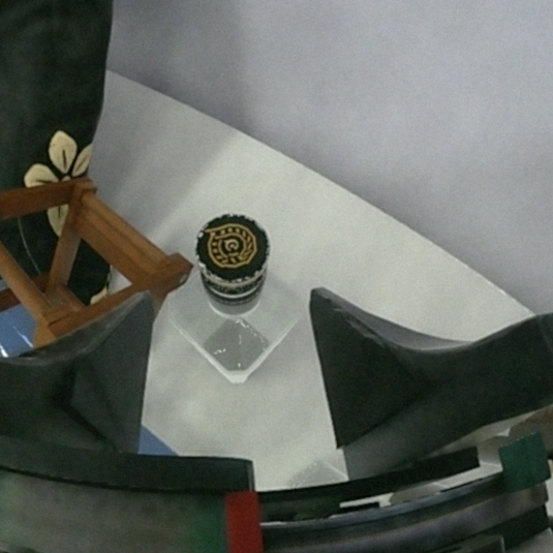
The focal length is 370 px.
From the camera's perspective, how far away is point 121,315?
0.109m

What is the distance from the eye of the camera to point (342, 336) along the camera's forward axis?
4.49 inches

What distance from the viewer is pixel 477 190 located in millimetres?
386

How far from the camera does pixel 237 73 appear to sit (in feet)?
1.428

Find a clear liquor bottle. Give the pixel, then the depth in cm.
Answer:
(209,323), 19.6 cm

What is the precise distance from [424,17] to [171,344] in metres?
0.417

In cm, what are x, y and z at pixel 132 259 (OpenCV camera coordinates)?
(-11.0, -1.2, 26.6)

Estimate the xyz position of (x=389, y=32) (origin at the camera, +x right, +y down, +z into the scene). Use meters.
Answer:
(0.113, -0.226, 0.282)

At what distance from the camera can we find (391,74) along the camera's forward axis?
0.324 m

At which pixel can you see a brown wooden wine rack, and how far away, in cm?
(145, 275), 26.5 cm

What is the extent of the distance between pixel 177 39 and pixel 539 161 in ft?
1.575

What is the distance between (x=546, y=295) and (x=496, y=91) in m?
0.328

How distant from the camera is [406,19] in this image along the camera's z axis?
26.0 centimetres

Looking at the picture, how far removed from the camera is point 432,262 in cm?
45.6

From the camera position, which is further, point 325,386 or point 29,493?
point 325,386

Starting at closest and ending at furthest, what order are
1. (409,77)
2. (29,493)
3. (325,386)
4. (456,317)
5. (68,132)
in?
1. (29,493)
2. (325,386)
3. (68,132)
4. (409,77)
5. (456,317)

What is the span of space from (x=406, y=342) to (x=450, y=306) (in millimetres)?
403

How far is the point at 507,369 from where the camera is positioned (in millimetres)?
46

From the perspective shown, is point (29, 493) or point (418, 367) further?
point (418, 367)
